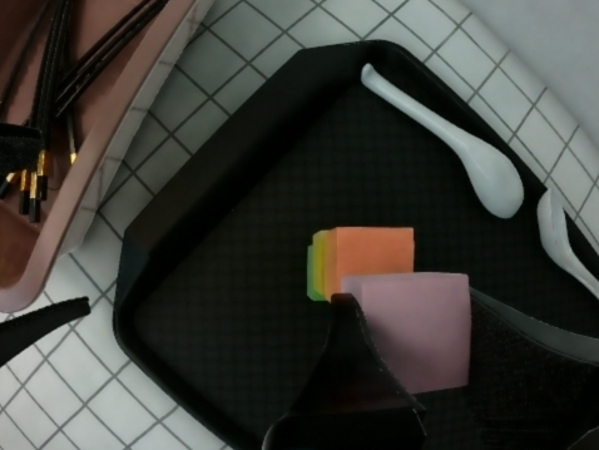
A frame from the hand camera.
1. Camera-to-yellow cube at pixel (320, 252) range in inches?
Approx. 7.7 inches
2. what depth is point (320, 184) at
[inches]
Approx. 10.3 inches
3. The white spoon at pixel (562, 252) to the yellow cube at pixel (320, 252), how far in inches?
Approx. 8.8 inches
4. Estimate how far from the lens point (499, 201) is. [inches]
Approx. 9.9 inches
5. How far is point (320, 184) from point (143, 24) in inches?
Approx. 7.1 inches
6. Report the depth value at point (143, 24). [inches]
Approx. 9.7 inches
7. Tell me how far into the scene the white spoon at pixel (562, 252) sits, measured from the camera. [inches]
Approx. 10.6 inches
